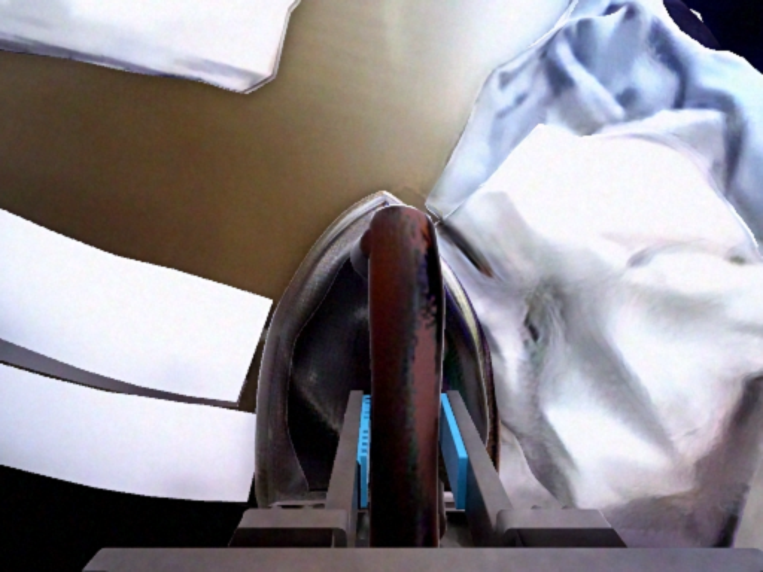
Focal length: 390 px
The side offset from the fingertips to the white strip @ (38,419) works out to 0.252 meters left.
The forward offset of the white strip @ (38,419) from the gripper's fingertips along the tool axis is 0.087 meters.
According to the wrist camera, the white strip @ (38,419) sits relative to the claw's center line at 0.053 meters down.
